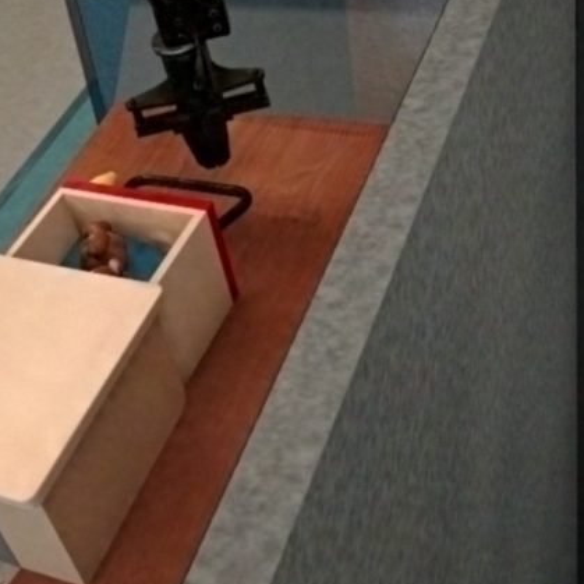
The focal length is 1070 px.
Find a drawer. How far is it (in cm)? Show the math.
Location: (190, 220)
Opposite edges: (68, 179), (234, 301)
Apparent span = sqrt((234 - 68)**2 + (301 - 179)**2) = 206 px
Actual span ~ 14.1 cm
Depth = focal length * actual span / apparent span = 1070 * 14.1 / 206 = 73.2 cm
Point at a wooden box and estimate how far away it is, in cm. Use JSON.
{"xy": [82, 378], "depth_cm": 57.0}
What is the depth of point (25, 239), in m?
0.70
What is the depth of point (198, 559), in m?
0.25
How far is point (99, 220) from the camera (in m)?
0.71
